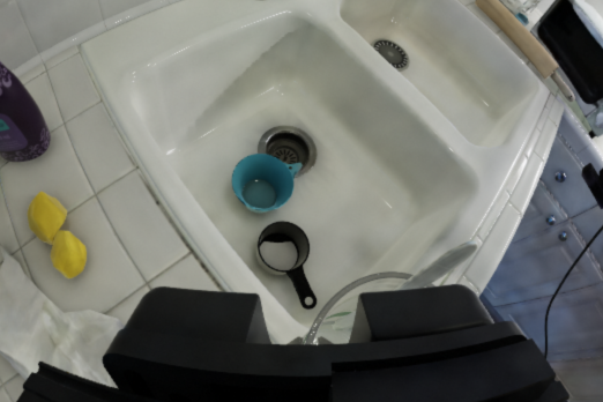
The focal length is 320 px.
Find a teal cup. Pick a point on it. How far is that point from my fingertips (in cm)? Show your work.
Where the fingertips would meet: at (309, 343), depth ~ 14.0 cm
Teal cup: at (257, 186), depth ~ 54.2 cm
Forward = object depth - fingertip depth = 54.2 - 14.0 = 40.2 cm
Right of the fingertips ~ -9.1 cm
Down from the fingertips ~ -5.0 cm
Straight-line distance = sqrt(forward**2 + right**2 + down**2) = sqrt(40.2**2 + (-9.1)**2 + (-5.0)**2) = 41.5 cm
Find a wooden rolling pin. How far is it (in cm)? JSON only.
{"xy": [543, 67], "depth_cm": 61.4}
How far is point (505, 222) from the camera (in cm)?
39.5
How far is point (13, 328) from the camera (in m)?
0.184
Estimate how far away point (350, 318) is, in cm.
20.1
